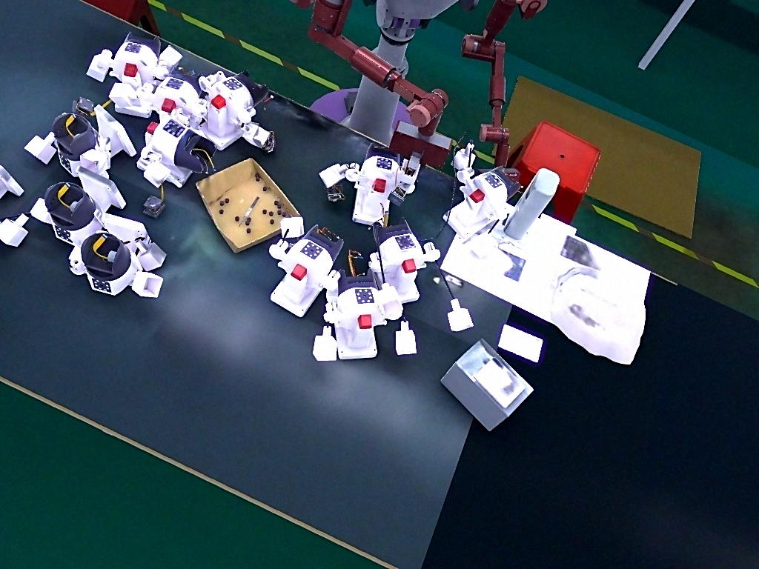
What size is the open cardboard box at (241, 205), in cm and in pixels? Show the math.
Physical span ≈ 21.9 cm
Opposite edges: (213, 221), (277, 186)
Apparent span = sqrt((277 - 213)^2 + (221 - 186)^2) = 73 px
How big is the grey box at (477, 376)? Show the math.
Physical span ≈ 19.3 cm
Opposite edges: (459, 358), (512, 411)
Apparent span = sqrt((512 - 459)^2 + (411 - 358)^2) = 75 px
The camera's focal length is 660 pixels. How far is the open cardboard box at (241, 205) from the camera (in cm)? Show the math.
Depth = focal length * physical span / apparent span = 660 * 21.9 / 73 = 198.0 cm
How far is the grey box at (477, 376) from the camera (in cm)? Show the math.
Depth = focal length * physical span / apparent span = 660 * 19.3 / 75 = 169.8 cm
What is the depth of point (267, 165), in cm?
210.7
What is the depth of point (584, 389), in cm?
195.8
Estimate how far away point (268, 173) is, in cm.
209.3
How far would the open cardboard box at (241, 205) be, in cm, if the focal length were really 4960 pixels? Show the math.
Depth = focal length * physical span / apparent span = 4960 * 21.9 / 73 = 1488.0 cm
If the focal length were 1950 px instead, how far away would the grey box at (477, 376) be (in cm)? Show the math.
Depth = focal length * physical span / apparent span = 1950 * 19.3 / 75 = 501.8 cm
